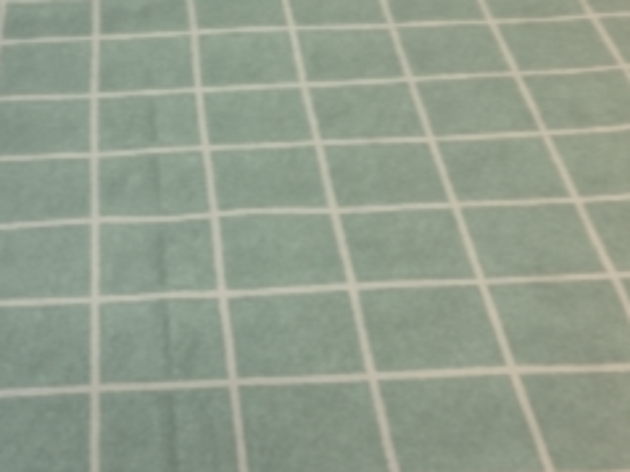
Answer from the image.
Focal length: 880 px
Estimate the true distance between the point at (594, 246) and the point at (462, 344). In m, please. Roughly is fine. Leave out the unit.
0.07
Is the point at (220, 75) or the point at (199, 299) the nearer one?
point at (199, 299)
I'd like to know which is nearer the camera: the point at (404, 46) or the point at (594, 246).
point at (594, 246)
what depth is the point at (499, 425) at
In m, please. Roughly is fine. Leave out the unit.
0.31
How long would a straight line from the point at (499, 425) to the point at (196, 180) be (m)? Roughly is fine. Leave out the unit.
0.15
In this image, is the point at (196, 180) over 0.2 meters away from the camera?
Yep.
